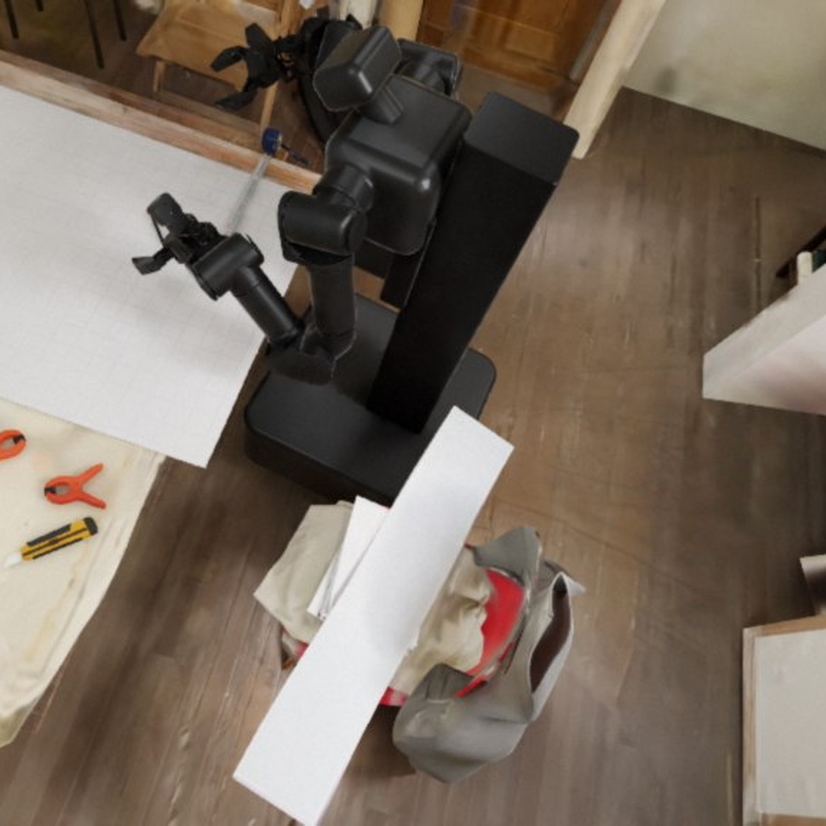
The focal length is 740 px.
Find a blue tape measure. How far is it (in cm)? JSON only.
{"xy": [268, 146], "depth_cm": 191.6}
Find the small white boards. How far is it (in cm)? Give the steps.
Location: (356, 542)
Opposite edges: (329, 613), (372, 504)
Apparent span = √((372 − 329)² + (613 − 504)²) = 117 px
Real span ≈ 27.2 cm
Depth = focal length × real span ÷ apparent span = 740 × 27.2 ÷ 117 = 172.0 cm
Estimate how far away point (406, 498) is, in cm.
178.6
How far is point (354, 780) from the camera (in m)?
1.993
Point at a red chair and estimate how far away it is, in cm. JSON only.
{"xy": [499, 590], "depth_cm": 168.4}
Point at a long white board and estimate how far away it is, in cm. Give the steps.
Location: (333, 713)
Opposite edges: (273, 804), (473, 417)
Apparent span = √((473 − 273)² + (804 − 417)²) = 436 px
Real span ≈ 99.4 cm
Depth = focal length × real span ÷ apparent span = 740 × 99.4 ÷ 436 = 168.7 cm
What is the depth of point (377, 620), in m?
1.663
